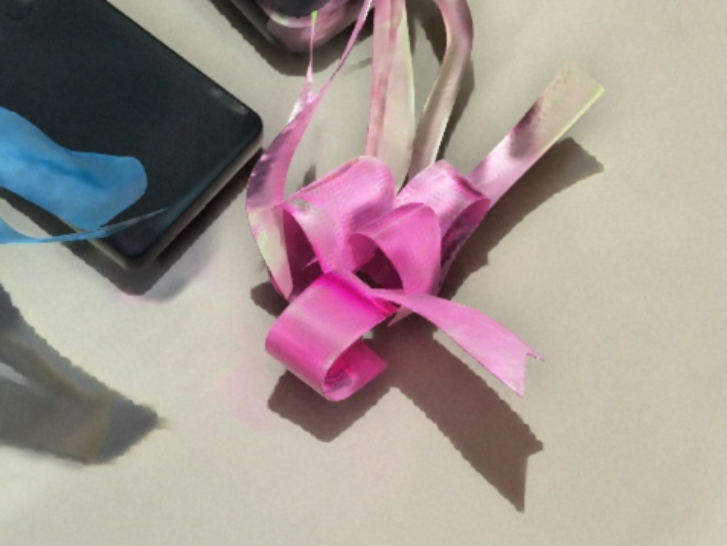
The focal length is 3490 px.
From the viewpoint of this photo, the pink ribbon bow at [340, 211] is 0.761 meters away.
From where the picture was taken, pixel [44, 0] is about 0.799 meters away.
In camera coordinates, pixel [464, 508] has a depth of 0.761 meters.
